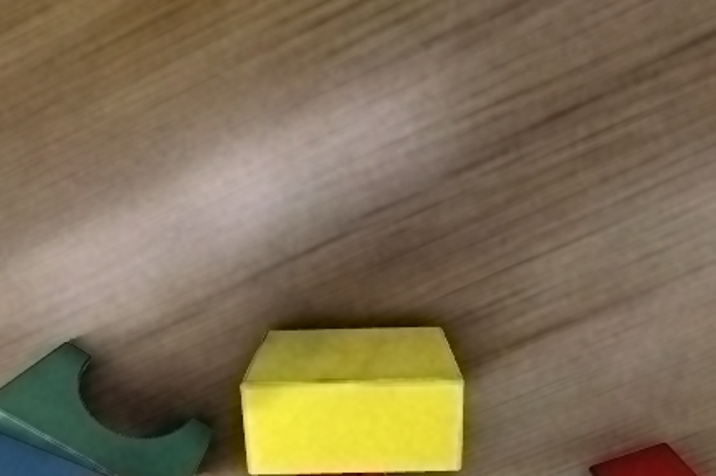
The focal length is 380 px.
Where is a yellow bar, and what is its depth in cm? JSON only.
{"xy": [362, 420], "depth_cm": 10.3}
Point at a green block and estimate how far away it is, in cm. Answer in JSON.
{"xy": [37, 404], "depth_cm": 10.9}
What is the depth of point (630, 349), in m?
0.133
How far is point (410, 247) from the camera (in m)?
0.126
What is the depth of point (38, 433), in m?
0.103
